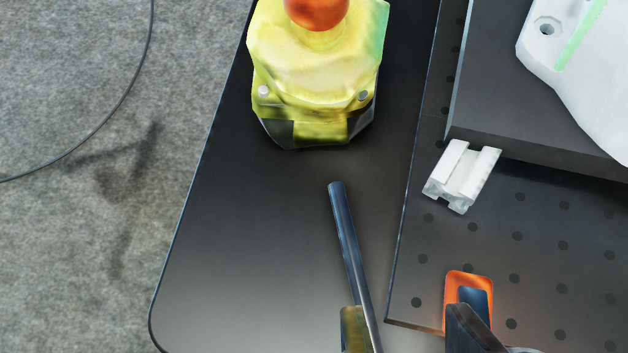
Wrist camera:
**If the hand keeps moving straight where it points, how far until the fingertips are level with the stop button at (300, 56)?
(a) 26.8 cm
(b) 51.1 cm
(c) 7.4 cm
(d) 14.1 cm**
(d)

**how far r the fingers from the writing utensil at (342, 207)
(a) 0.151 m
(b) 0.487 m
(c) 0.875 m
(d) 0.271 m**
(a)

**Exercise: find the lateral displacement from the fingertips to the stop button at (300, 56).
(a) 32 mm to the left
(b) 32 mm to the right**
(a)

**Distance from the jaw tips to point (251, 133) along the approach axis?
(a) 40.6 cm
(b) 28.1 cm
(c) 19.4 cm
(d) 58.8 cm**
(c)

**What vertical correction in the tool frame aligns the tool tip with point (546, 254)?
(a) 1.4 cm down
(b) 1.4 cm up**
(a)

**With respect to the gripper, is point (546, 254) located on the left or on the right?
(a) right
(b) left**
(a)

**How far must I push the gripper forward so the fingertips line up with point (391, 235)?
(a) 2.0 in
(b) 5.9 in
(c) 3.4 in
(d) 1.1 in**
(b)

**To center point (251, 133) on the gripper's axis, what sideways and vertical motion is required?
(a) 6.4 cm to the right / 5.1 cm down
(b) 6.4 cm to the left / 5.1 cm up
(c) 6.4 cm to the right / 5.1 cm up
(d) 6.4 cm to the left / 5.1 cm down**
(b)

